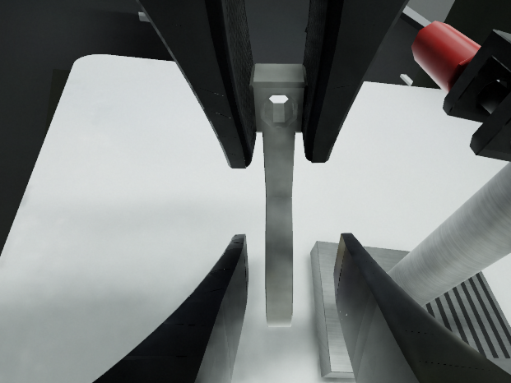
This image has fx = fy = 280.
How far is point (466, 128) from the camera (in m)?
0.418
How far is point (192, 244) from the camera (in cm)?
19.7
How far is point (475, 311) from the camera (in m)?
0.191
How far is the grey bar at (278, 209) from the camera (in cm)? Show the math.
Actual size ~ 8.1 cm
Edge pixels: (278, 64), (278, 327)
Size in pixels = 327 - 64 = 263 px
Distance = focal length * actual size / size in pixels = 280 * 8.1 / 263 = 8.6 cm
